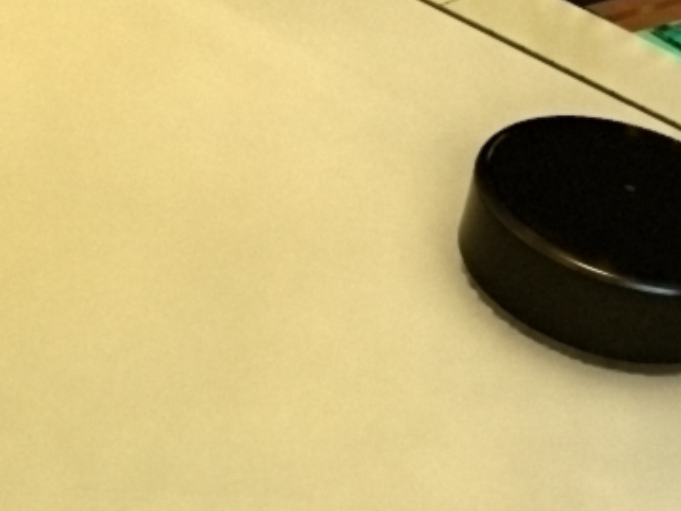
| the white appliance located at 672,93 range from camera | 28cm. |
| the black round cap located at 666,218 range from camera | 21cm. |
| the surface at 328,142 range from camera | 24cm. |
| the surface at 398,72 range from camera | 27cm. |
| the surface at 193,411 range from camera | 18cm. |
